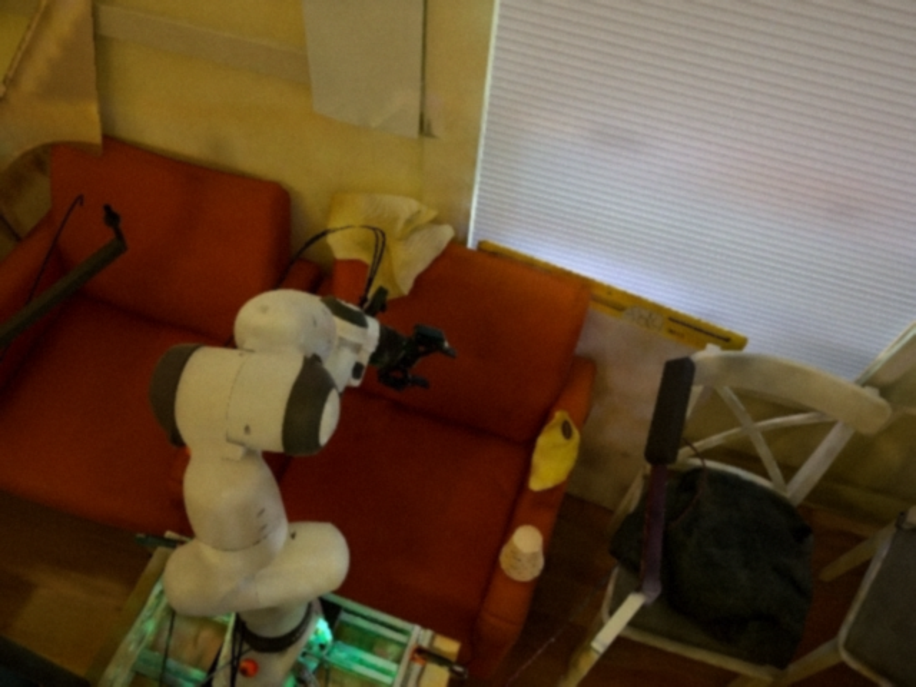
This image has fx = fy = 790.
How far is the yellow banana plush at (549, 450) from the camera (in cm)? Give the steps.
Real span ≈ 9.3 cm
Edges: (535, 446), (576, 458)
Apparent span = √((576 − 535)² + (458 − 446)²) = 43 px
Depth = focal length × real span ÷ apparent span = 790 × 9.3 ÷ 43 = 170.9 cm
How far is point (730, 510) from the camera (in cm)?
176.4
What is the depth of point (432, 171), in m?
1.680
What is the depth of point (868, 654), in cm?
174.0
